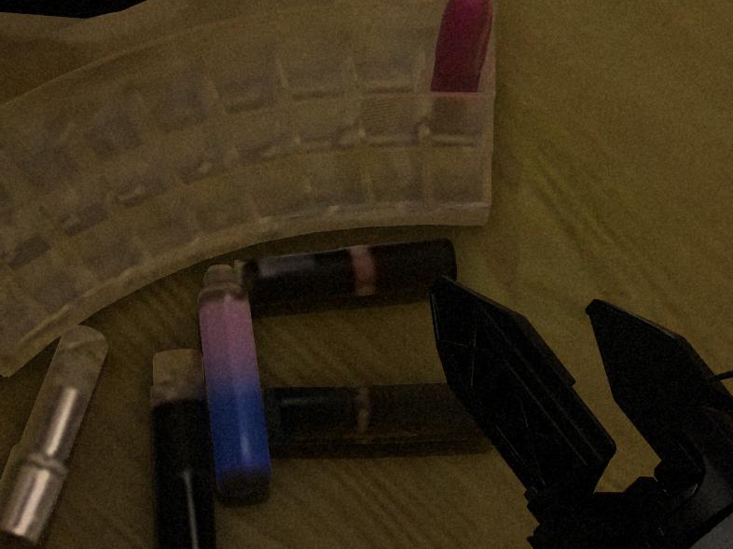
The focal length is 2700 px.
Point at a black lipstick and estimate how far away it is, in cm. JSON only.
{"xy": [322, 424], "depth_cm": 94.8}
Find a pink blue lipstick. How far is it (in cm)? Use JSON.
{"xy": [239, 352], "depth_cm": 95.9}
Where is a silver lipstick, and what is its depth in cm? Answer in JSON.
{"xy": [54, 418], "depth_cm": 93.8}
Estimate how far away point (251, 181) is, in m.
1.003
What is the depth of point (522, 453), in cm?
73.7
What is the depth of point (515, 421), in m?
0.737
